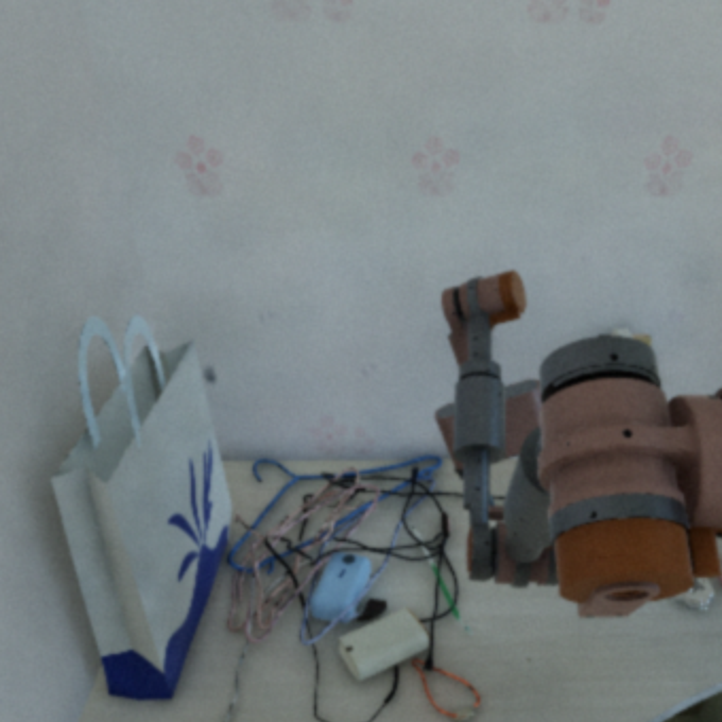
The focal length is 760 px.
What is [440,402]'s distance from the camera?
128.2 cm

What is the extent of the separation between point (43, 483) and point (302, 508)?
0.43 m

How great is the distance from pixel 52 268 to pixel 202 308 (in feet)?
1.08

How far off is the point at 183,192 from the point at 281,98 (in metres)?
0.20

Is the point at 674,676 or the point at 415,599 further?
the point at 415,599

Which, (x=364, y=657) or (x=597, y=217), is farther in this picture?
(x=597, y=217)

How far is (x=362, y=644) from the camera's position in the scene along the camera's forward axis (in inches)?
37.23

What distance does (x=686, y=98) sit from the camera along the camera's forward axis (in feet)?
3.35

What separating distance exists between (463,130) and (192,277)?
46.0 cm

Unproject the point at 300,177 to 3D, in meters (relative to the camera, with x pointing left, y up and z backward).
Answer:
(0.080, 0.255, -1.114)

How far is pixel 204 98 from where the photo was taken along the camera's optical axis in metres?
1.07

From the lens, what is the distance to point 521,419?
0.98 metres

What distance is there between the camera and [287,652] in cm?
98.5

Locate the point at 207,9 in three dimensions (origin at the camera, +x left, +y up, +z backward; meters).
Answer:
(0.187, 0.435, -1.021)

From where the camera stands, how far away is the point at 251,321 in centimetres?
123.1

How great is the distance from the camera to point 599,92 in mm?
1028
